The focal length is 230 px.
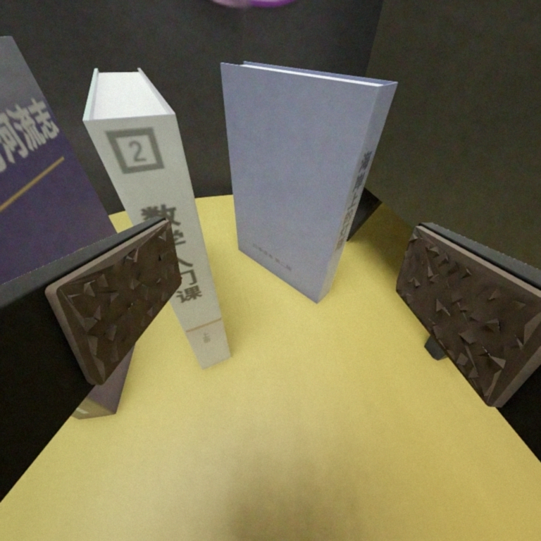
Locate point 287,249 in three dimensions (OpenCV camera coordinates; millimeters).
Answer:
(23, -29, 321)

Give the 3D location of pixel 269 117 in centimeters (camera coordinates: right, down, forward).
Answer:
(-0.1, -15.1, 23.2)

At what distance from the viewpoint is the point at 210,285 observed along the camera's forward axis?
183 mm

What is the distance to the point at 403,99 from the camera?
0.839 ft

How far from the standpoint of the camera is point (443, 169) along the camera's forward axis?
0.228 metres

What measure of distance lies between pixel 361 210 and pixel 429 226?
13.61 inches

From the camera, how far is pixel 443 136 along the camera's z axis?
0.729 feet

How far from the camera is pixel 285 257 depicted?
1.092 feet

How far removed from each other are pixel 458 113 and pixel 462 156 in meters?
0.037

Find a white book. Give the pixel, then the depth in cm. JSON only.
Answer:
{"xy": [132, 102], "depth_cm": 12.6}

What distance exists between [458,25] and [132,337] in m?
0.321

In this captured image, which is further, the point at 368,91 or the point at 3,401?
the point at 368,91

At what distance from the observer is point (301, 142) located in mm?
221

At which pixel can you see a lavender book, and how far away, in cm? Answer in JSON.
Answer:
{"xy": [318, 157], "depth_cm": 21.7}

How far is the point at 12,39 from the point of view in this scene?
0.154 m

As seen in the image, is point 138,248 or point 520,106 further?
point 520,106

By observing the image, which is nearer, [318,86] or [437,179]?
[318,86]

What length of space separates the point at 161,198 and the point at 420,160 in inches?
10.37

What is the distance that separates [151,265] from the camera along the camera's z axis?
0.067m
